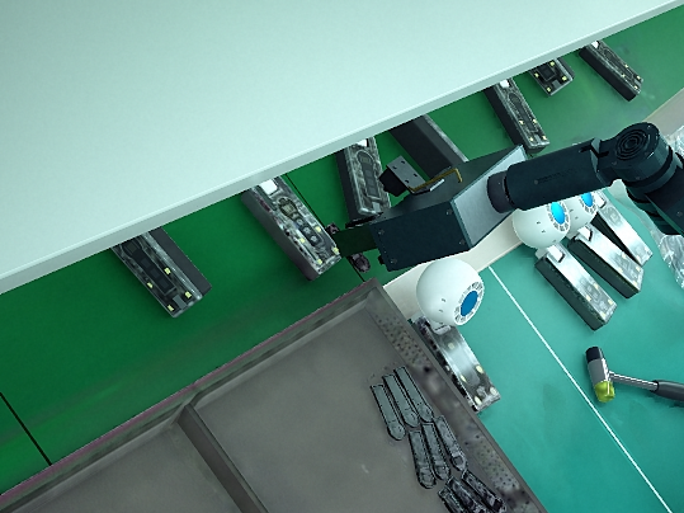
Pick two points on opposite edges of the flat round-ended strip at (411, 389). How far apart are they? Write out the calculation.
Actual span ≈ 6.0 cm
Endpoints: (399, 367), (431, 422)
Span in pixels = √((431 - 399)² + (422 - 367)²) = 64 px
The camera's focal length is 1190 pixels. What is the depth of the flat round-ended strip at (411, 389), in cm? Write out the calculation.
Depth = focal length × actual span / span in pixels = 1190 × 6.0 / 64 = 111.6 cm
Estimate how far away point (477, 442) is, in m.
1.12
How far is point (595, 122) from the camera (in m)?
1.64
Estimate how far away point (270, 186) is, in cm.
112.4
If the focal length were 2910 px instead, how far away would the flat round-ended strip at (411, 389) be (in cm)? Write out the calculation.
Depth = focal length × actual span / span in pixels = 2910 × 6.0 / 64 = 272.8 cm
